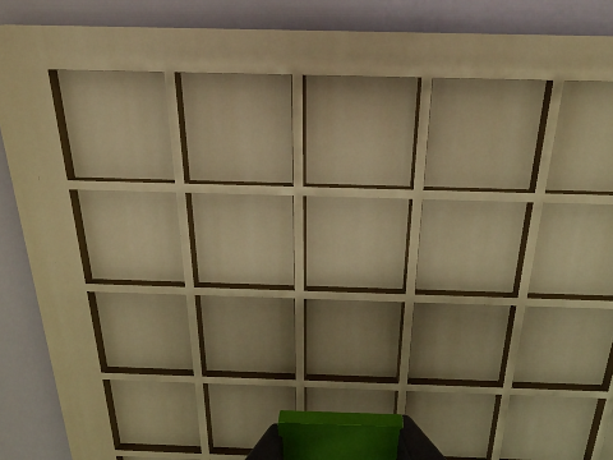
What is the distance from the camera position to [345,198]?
0.400ft

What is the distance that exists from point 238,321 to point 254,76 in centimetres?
6.5

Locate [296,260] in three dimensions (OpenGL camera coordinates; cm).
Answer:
(-0.2, -0.8, -12.6)

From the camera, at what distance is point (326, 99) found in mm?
114

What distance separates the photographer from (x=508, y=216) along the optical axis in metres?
0.119

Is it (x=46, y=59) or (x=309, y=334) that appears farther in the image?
(x=309, y=334)

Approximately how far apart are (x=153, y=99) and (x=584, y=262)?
0.373 feet

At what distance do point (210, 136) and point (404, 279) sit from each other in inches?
2.39

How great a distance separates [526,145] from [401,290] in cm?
4.7

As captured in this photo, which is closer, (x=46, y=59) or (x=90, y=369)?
(x=46, y=59)

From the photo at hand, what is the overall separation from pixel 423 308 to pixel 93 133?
3.71 inches

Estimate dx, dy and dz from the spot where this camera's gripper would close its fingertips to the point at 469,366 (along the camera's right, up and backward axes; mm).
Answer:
(38, 8, -28)

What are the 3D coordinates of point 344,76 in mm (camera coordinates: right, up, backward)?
(9, 35, -112)

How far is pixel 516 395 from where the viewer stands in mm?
137

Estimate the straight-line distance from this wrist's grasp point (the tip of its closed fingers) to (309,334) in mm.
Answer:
35

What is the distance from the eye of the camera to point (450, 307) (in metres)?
0.130

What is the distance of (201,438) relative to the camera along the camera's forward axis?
0.149 meters

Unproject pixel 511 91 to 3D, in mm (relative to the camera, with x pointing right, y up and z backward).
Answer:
(47, 32, -109)

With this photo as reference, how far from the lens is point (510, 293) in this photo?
0.414ft

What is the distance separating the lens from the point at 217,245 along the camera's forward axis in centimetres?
13.0

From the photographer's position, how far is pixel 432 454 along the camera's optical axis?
3.28 inches

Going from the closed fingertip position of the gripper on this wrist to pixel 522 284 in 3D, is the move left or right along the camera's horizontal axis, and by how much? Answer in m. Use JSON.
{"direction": "right", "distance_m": 0.048}

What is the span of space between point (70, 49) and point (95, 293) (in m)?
0.063

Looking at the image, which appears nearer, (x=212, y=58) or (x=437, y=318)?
(x=212, y=58)

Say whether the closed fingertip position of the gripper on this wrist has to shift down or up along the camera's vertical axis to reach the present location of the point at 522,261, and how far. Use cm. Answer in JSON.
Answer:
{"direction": "up", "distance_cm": 3.9}
